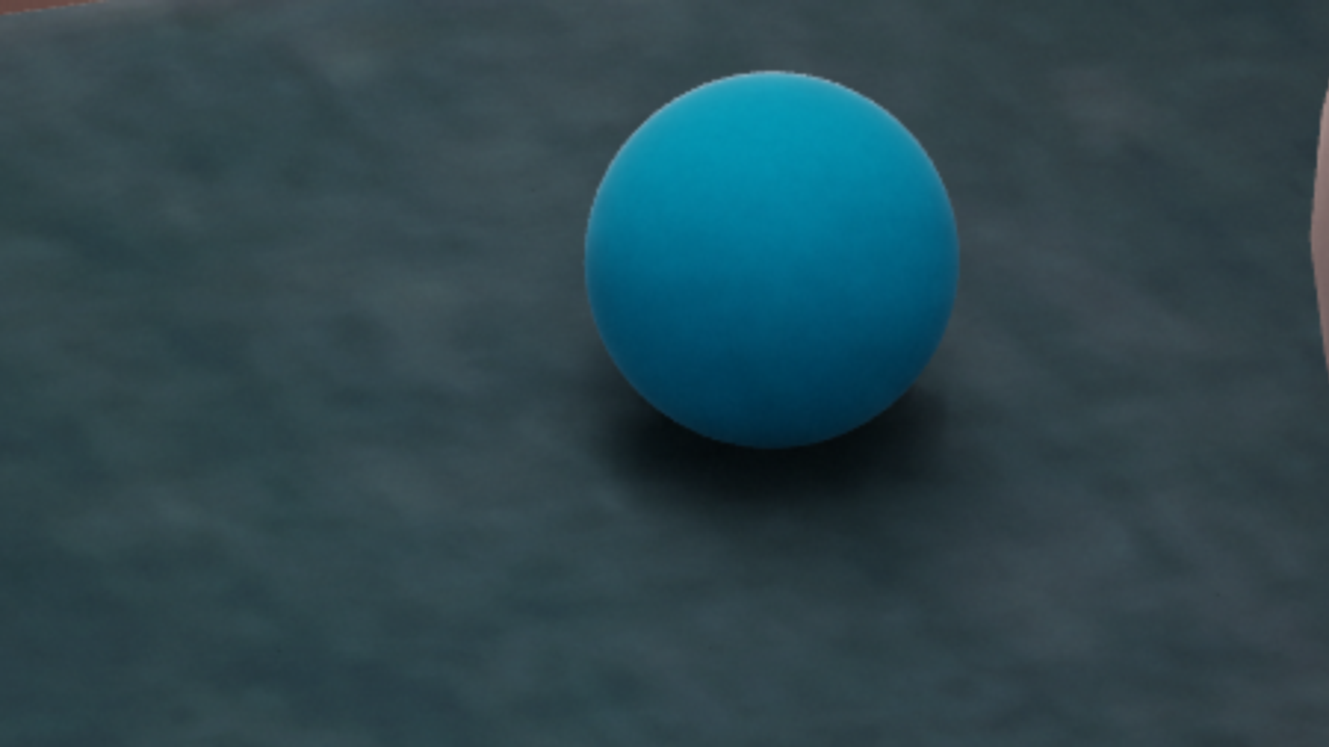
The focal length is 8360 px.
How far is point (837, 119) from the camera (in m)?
1.368
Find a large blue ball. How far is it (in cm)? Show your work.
Pixel: (757, 264)
Edge pixels: (772, 70), (772, 448)
Span in the image = 448 − 70 = 378 px
True span ≈ 6.2 cm
Depth = focal length × true span ÷ span in the image = 8360 × 6.2 ÷ 378 = 137.1 cm
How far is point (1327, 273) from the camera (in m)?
0.786
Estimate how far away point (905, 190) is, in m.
1.367
